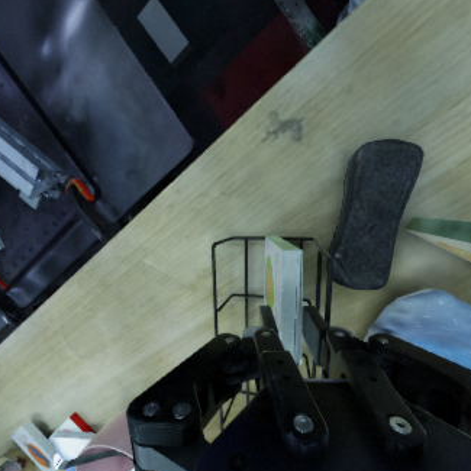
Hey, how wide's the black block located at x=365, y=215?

Approximately 0.050 meters

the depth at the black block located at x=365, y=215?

Approximately 0.211 meters

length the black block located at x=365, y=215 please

Approximately 0.126 meters

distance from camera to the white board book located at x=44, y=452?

Approximately 0.429 meters

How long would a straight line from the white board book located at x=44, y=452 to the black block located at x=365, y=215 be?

Approximately 0.616 meters

